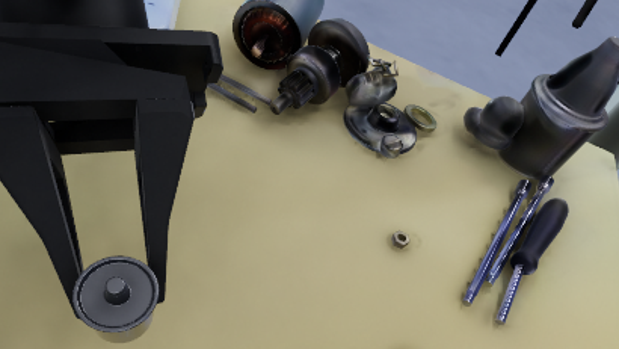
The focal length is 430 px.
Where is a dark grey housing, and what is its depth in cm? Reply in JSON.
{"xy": [538, 135], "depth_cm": 38.9}
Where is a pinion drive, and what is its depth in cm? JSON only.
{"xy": [346, 58], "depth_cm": 39.6}
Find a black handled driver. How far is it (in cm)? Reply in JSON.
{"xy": [520, 260], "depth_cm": 33.4}
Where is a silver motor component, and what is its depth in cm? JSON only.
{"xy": [274, 30], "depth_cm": 37.7}
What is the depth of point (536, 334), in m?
0.314
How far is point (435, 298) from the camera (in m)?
0.309
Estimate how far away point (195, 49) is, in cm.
17.0
